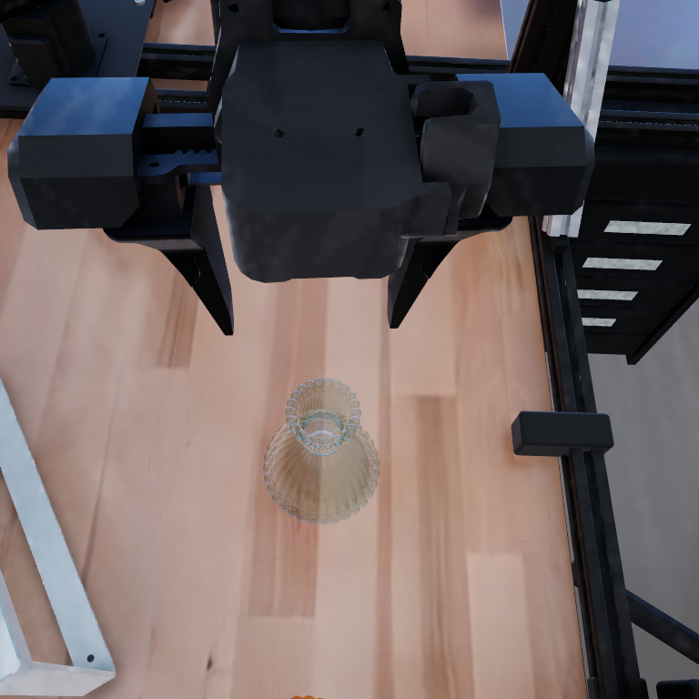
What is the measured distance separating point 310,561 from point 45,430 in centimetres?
18.2

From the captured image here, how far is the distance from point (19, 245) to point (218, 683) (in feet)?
1.064

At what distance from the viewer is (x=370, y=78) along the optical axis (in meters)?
0.175

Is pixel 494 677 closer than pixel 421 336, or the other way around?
pixel 494 677

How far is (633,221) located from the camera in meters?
0.616

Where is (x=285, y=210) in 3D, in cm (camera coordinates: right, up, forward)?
(-1.5, 3.2, 15.5)

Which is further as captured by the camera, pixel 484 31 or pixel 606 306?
pixel 606 306

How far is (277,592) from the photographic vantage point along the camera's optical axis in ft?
1.238

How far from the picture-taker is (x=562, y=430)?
40.3cm

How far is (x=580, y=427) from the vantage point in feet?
1.327

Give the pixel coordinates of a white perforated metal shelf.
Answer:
[18,454]

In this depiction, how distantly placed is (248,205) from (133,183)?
0.068m

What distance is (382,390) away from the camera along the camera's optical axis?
1.435ft

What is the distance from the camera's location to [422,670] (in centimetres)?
36.2

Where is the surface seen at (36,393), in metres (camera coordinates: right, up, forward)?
(-0.198, -0.028, 0.426)

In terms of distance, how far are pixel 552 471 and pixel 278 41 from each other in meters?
0.320

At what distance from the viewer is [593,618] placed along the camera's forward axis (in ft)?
1.181

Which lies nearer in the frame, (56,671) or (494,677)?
(56,671)
